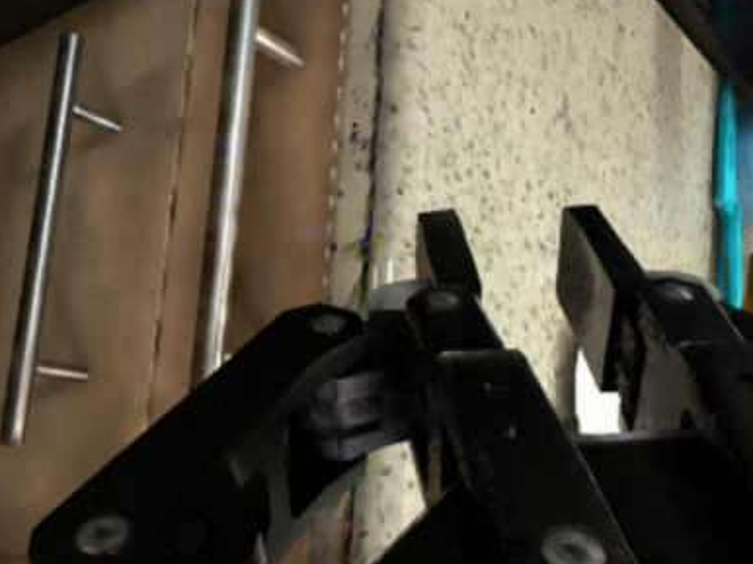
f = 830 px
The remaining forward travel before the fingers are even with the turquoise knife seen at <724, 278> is 26.2 cm.
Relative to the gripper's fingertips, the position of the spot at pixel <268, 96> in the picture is higher.
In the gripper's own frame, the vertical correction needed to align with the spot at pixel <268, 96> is 2.2 cm down.
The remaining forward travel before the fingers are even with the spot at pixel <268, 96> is 20.8 cm.
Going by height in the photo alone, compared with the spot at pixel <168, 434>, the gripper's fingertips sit higher.
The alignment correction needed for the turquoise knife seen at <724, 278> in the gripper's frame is 18.5 cm to the right and 14.4 cm down.
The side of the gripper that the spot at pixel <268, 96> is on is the left.
